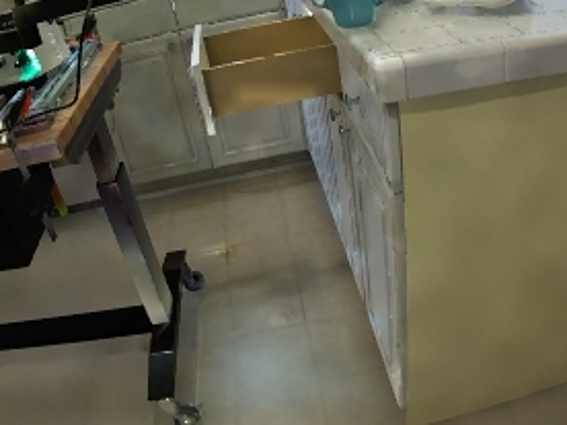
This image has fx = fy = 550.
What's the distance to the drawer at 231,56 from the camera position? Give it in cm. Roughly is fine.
136 cm

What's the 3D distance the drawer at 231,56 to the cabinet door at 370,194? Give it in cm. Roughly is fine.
56 cm

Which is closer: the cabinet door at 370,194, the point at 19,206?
the cabinet door at 370,194

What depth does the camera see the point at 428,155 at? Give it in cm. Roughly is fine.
83 cm

